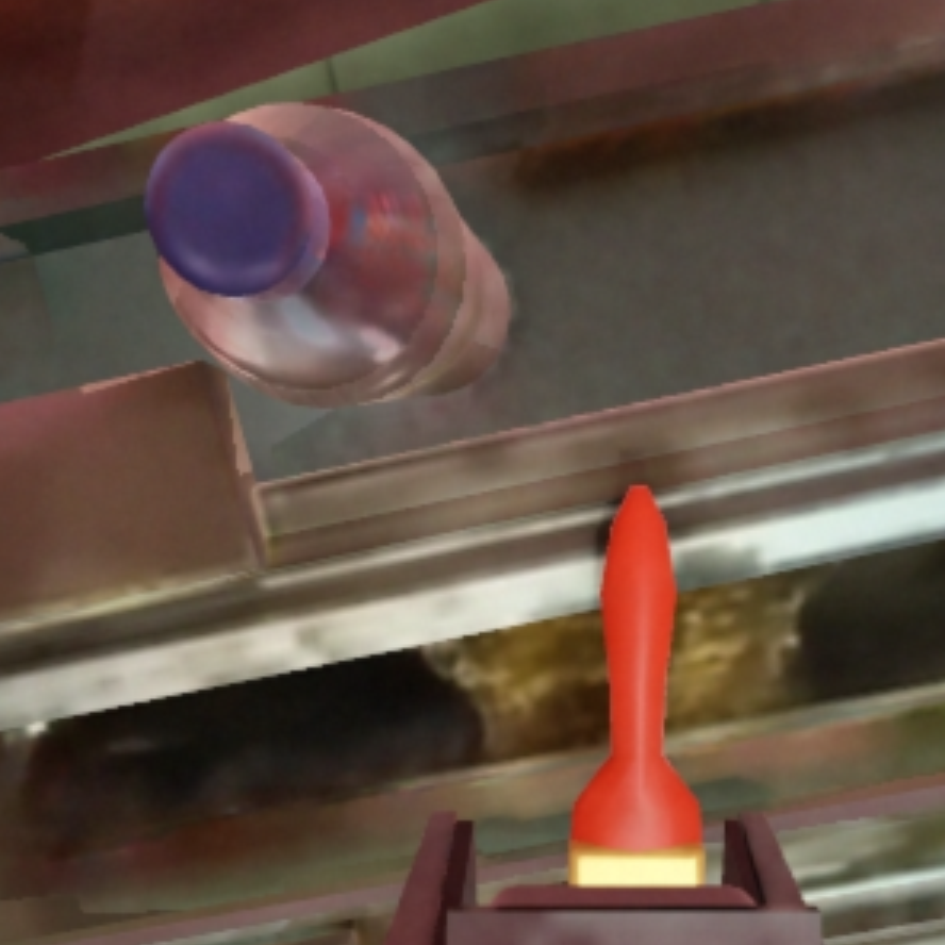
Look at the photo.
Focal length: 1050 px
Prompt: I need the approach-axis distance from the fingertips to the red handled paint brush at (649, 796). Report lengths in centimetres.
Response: Roughly 9.7 cm

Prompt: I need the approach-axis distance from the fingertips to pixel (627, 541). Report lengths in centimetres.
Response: Roughly 11.0 cm

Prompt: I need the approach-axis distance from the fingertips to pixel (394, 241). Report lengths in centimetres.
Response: Roughly 10.1 cm

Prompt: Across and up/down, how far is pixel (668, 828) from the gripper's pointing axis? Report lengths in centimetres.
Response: 2.2 cm to the right / 5.1 cm down

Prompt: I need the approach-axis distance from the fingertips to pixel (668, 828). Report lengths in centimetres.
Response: Roughly 9.6 cm

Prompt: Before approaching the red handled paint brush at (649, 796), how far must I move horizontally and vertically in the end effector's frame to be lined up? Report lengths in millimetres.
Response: 17 mm to the right / 42 mm down

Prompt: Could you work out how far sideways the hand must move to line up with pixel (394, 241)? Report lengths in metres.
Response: 0.044 m to the left

